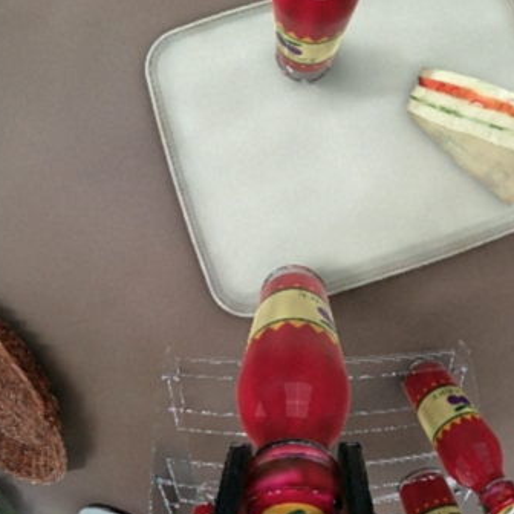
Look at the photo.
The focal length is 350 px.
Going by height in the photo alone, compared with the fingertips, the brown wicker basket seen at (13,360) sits higher.
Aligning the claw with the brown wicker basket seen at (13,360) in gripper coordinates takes 0.292 m to the left and 0.091 m down.
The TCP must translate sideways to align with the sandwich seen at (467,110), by 0.135 m to the right.
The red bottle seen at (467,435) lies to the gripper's right.
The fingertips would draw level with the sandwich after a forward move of 0.171 m.
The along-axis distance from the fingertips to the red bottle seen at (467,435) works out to 0.098 m.
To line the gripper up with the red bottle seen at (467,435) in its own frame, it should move 0.128 m to the right and 0.099 m down.
